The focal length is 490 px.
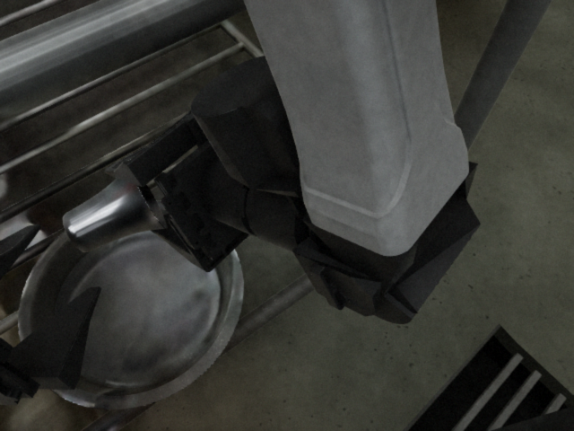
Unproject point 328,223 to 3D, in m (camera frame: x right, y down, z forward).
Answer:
(0.019, 0.003, 0.223)

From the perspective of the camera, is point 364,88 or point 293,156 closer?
point 364,88

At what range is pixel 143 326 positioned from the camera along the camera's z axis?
607 mm

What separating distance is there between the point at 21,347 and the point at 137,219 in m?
0.14

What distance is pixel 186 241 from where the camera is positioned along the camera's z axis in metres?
0.38

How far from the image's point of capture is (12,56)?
0.594 feet

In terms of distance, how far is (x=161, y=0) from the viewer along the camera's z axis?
20.1 centimetres

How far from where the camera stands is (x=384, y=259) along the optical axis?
0.21 metres

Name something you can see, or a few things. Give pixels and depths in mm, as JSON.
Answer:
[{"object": "steel drying rack", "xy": [90, 42], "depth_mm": 191}, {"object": "floor drain grate", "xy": [475, 408], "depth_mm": 689}, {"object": "small steel cup", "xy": [86, 226], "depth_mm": 390}]

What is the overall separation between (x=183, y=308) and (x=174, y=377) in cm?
9.5

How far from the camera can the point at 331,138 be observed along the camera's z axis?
190 mm

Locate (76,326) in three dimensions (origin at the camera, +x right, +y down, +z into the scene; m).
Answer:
(-0.165, 0.087, 0.383)

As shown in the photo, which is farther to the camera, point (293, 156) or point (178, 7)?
point (293, 156)

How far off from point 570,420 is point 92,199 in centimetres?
42.9

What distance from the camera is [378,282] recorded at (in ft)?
0.75

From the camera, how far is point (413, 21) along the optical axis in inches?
6.23

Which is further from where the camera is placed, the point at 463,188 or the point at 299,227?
the point at 299,227

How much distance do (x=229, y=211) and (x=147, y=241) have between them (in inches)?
14.72
